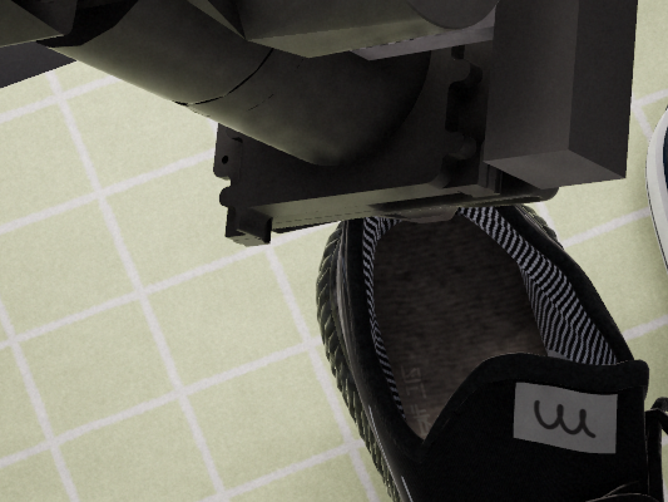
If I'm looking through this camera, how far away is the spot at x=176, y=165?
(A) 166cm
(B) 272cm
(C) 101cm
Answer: (C)
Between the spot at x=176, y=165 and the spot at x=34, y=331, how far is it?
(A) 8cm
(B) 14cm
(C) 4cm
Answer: (A)
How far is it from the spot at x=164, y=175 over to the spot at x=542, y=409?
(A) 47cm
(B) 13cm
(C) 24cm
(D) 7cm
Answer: (C)
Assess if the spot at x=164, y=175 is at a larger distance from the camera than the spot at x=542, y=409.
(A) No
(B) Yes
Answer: (B)
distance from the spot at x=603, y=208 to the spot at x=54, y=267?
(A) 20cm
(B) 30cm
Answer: (A)
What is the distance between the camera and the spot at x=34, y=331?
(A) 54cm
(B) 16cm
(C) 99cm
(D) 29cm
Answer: (C)
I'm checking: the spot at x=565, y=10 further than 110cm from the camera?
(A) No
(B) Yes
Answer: (A)
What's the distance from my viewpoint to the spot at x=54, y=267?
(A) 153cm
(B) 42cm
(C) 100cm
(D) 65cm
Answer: (C)
